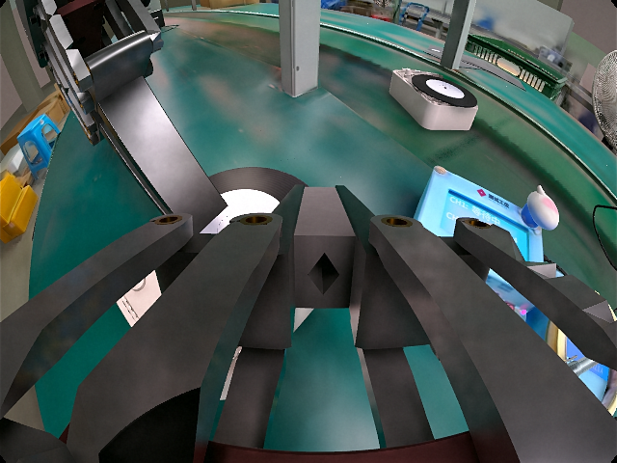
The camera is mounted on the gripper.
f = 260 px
Between the grey metal post seen at <303, 68> and the white figurine seen at <531, 213>, what's closest to the camera?
The white figurine.
Can you tell if the white record player seen at <444, 112> is closer to the camera than pixel <165, 86>? (Y/N)
Y.
The grey metal post seen at <303, 68> from pixel <284, 252>, distance? Write numbers in words.
Thirty-four centimetres.
How far off is pixel <227, 218> from whoever took this picture? Write numbers in words.
Fifteen centimetres.
what depth is pixel <190, 41> at
Write numbers in words.
Sixty-five centimetres.
Under 30 centimetres from the camera, pixel <110, 342>? (Y/N)
Y.
